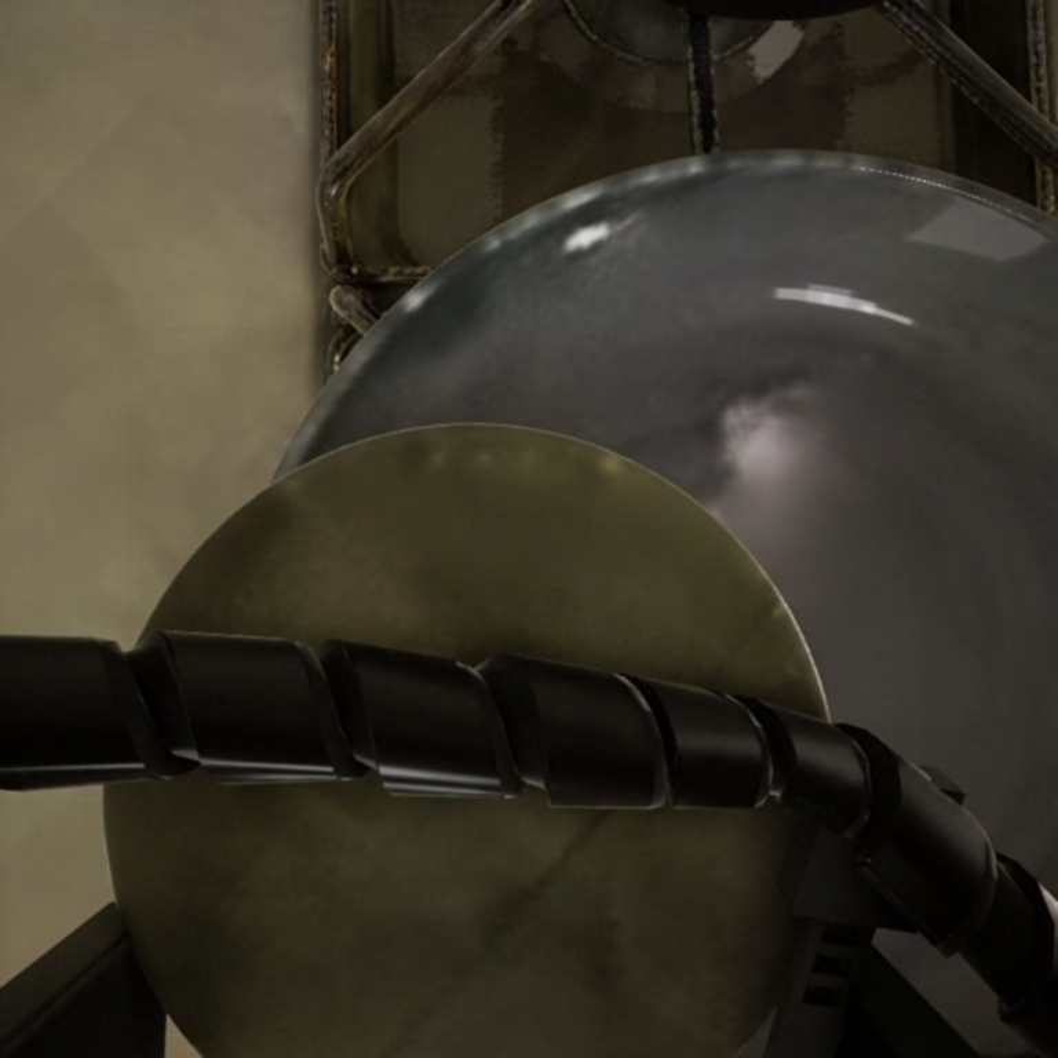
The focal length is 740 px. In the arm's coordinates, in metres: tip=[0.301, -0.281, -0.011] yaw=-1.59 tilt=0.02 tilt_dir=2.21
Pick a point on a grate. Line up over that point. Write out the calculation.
Grate: at (345, 161)
Where the gripper would land: (502, 788)
Offset right in the image ~ -0.041 m
Offset up in the image ~ 0.155 m
Image right, in the arm's axes = (cos(yaw), sin(yaw)) = (cos(-1.59), sin(-1.59)) = (-0.019, -1.000)
Image up, in the arm's axes = (-sin(yaw), cos(yaw)) = (1.000, -0.019)
Move = offset right * image right + offset up * image up = -0.041 * (-0.019, -1.000) + 0.155 * (1.000, -0.019) = (0.156, 0.038) m
Target = tip + move = (0.301, -0.281) + (0.156, 0.038) = (0.457, -0.243) m
Distance to move = sqrt(0.156**2 + 0.038**2) = 0.161 m
Lined up before moving (within 0.02 m)? 0.161 >= 0.02, so no
